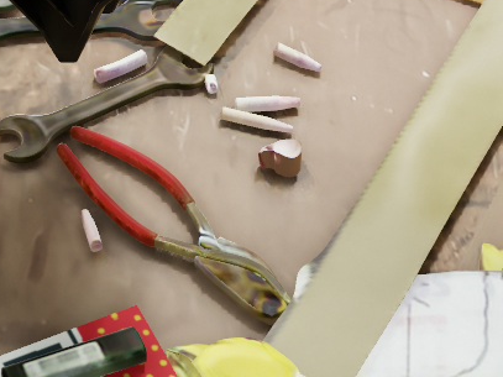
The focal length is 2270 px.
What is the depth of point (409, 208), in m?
1.329
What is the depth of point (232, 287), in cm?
128.6
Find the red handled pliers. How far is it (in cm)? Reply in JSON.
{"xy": [253, 288], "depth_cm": 128.6}
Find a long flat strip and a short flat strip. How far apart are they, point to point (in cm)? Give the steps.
Long flat strip: pixel (398, 216), depth ≈ 132.4 cm
Short flat strip: pixel (189, 29), depth ≈ 141.2 cm
Offset across the image ≈ 16.6 cm
Depth offset = 141.2 - 132.4 = 8.8 cm
Distance = sqrt(offset across the image^2 + depth offset^2) = sqrt(16.6^2 + 8.8^2) = 18.8 cm
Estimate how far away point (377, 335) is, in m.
1.265
